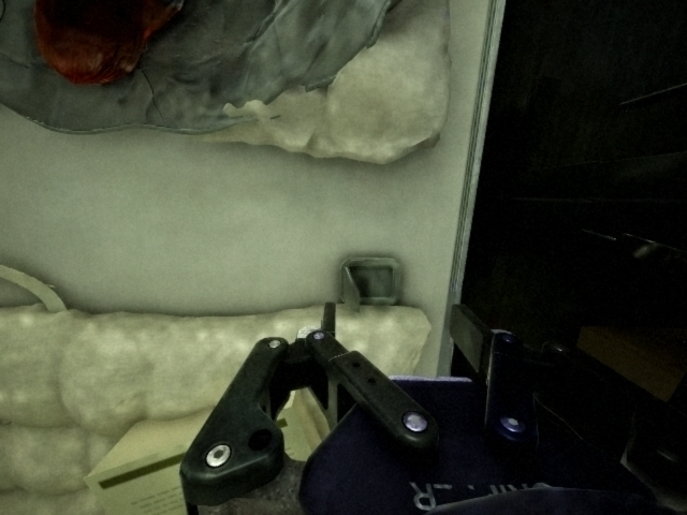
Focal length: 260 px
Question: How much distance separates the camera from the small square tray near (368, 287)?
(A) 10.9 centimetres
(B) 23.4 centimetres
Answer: (B) 23.4 centimetres

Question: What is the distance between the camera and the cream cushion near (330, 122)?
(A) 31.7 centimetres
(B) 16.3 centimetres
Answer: (B) 16.3 centimetres

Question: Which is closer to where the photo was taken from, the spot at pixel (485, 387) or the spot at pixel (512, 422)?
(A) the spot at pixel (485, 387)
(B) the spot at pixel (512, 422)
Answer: (B) the spot at pixel (512, 422)

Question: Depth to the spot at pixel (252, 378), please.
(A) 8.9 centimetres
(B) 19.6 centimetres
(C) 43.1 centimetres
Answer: (A) 8.9 centimetres

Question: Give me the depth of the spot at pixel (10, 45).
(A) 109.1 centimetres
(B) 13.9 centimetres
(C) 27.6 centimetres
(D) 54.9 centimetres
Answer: (B) 13.9 centimetres

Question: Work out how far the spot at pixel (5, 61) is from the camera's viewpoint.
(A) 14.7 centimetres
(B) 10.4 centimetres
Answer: (A) 14.7 centimetres

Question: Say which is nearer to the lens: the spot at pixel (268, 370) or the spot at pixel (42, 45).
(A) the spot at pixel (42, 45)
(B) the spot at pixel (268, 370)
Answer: (B) the spot at pixel (268, 370)

